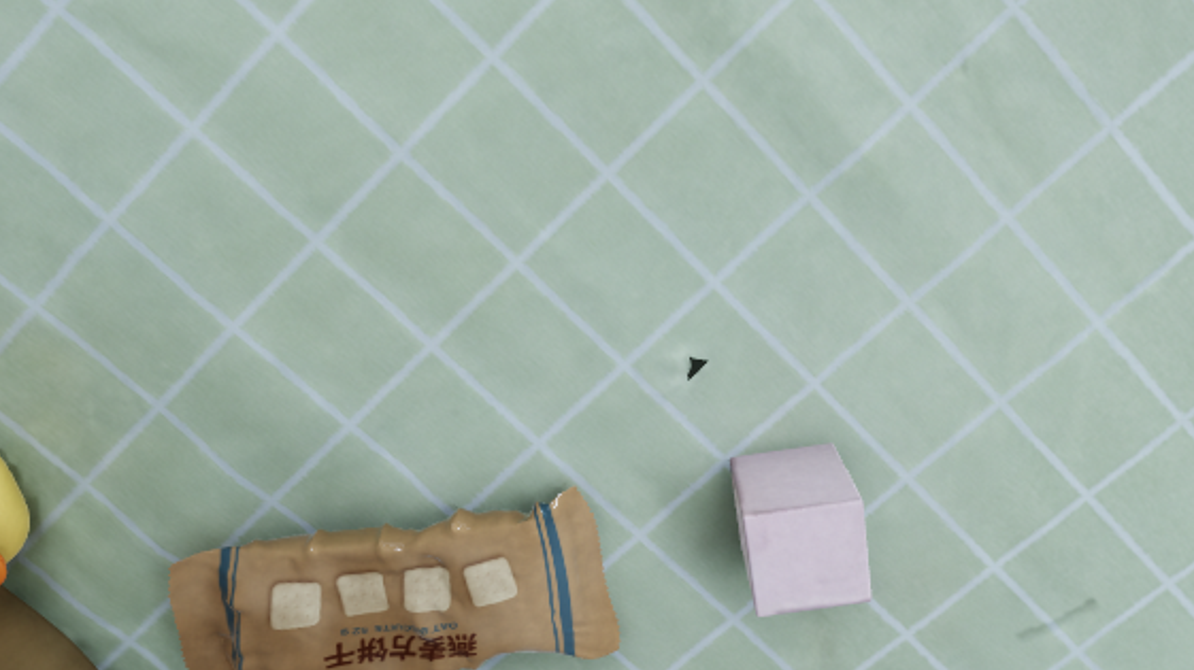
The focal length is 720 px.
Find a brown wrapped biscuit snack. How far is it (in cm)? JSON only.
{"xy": [405, 628], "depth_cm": 23.5}
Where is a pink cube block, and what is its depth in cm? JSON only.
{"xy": [792, 537], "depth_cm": 20.7}
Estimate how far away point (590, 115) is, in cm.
21.4
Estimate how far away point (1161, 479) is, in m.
0.243
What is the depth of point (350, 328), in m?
0.229
